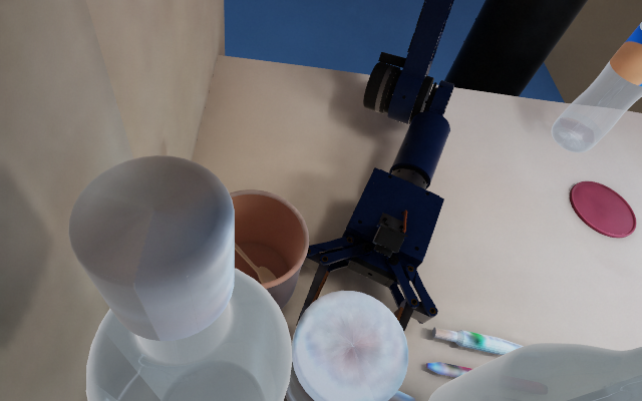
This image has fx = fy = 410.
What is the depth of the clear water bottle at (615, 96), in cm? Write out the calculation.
Actual span ≈ 5.9 cm
Edge pixels: (595, 79), (628, 108)
Span in the image = √((628 − 595)² + (108 − 79)²) = 44 px
Depth = focal length × actual span ÷ span in the image = 410 × 5.9 ÷ 44 = 55.0 cm
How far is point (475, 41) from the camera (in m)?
0.80
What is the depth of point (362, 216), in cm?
40.8
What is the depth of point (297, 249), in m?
0.37
